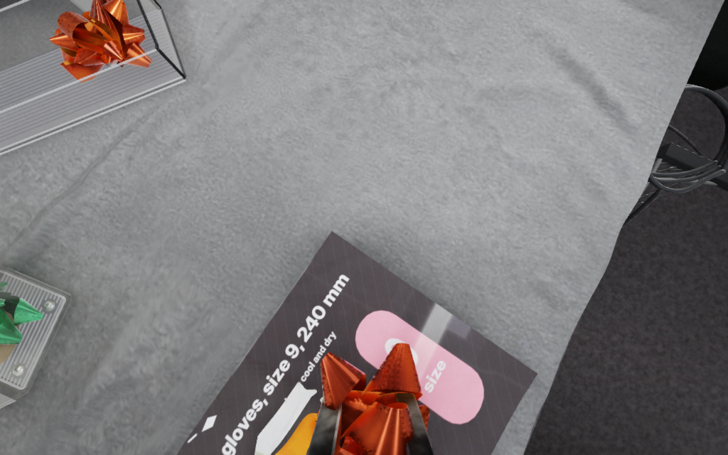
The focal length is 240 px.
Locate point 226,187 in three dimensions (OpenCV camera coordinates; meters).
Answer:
(-0.114, -0.033, 0.197)

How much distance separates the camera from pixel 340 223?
0.625ft

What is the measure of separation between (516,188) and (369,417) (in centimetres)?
19.1

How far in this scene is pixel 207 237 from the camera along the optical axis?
193 mm

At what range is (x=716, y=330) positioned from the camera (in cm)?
83.7

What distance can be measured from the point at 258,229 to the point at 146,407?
6.24 inches

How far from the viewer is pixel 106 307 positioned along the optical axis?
0.190m

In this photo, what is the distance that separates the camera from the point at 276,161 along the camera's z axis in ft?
0.647

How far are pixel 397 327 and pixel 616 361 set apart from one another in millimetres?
1197

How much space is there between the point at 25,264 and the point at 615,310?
1374 millimetres

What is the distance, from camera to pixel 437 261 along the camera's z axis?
186 mm

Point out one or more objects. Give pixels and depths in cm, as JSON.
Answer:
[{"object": "red bow", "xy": [372, 412], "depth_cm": 6.3}]

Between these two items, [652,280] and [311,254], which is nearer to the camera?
[311,254]

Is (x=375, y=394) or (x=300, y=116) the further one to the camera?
(x=300, y=116)

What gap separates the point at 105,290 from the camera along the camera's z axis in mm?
191

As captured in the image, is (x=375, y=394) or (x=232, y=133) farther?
(x=232, y=133)

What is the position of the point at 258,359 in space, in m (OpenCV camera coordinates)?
(-0.056, 0.070, 0.127)

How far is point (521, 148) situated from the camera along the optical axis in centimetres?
19.2
